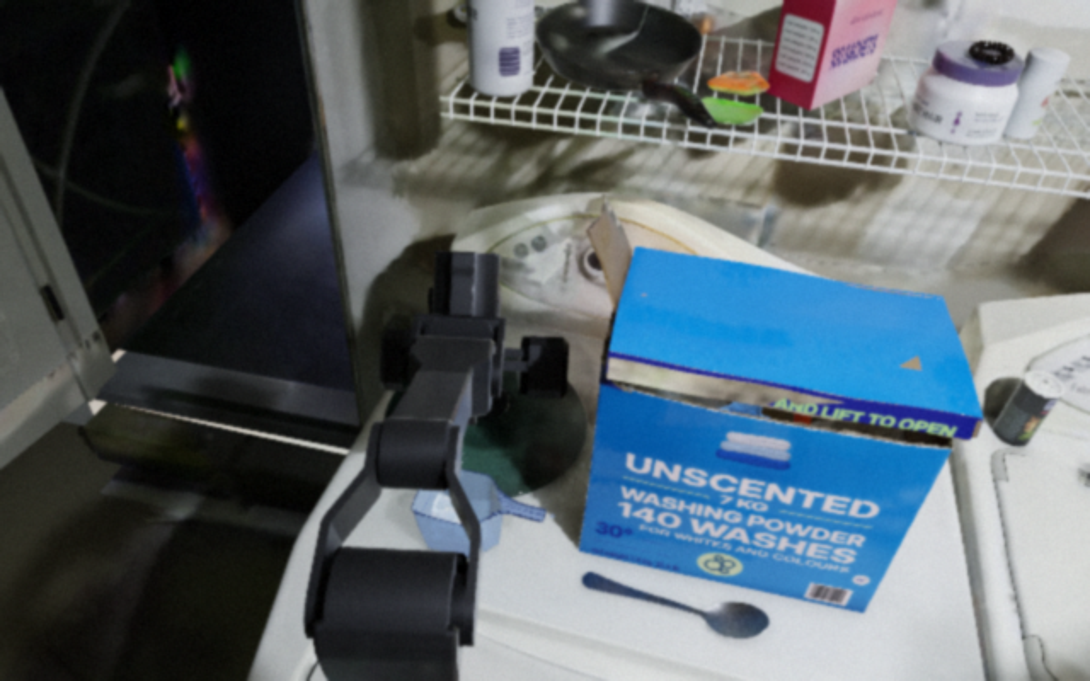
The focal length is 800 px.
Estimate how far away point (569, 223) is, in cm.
105.9
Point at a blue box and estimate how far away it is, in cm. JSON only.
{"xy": [866, 346], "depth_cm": 65.8}
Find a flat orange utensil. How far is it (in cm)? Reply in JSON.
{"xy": [736, 82], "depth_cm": 95.8}
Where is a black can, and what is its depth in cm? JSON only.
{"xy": [1049, 390], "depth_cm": 90.8}
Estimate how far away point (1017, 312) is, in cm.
100.6
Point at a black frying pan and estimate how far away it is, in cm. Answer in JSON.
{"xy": [576, 51], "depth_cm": 103.8}
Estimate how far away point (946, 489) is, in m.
0.908
